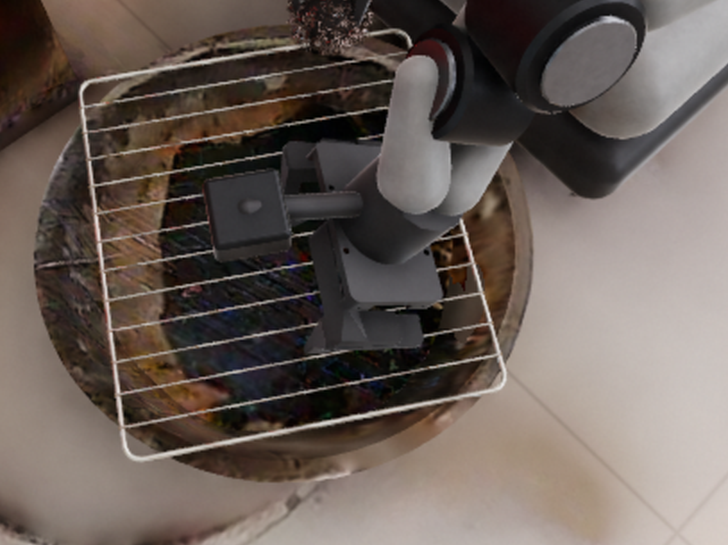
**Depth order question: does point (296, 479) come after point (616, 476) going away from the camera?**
no

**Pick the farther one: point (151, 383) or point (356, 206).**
point (151, 383)

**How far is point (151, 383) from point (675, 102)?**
about 18 inches

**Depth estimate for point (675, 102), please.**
about 26 inches

